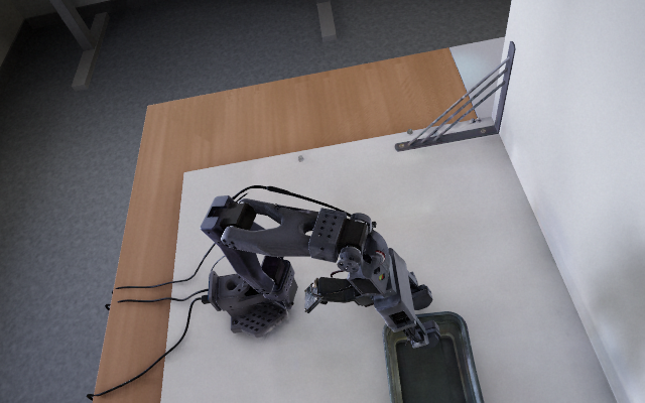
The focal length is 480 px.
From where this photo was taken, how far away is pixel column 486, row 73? Roughly 98.7cm.
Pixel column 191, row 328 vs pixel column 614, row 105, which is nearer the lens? Pixel column 614, row 105 is the nearer one.
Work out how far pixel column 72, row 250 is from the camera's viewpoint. Depth: 184.6cm.
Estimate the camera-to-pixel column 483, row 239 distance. Its depth is about 74.9cm.
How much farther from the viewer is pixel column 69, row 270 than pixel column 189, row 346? 106.7cm more distance.
